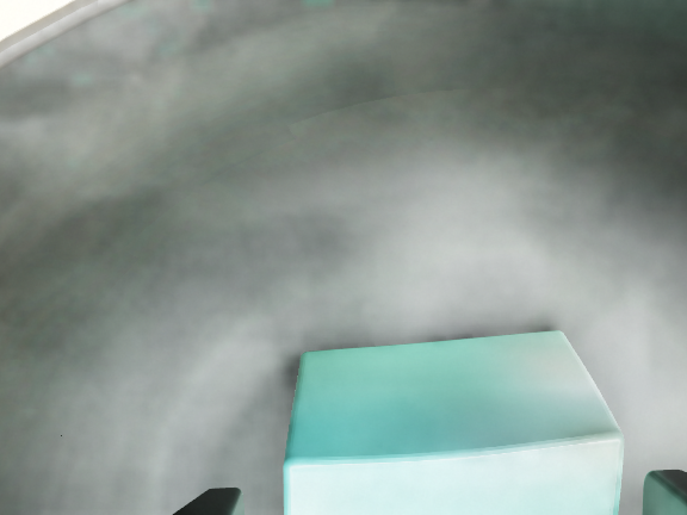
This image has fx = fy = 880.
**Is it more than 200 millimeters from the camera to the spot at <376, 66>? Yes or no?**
No

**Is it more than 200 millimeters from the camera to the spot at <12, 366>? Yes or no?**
No

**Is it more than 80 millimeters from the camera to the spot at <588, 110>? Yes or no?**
Yes

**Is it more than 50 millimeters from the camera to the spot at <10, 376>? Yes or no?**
Yes

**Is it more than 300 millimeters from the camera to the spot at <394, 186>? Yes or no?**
No

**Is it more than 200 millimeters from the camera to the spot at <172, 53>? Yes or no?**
No

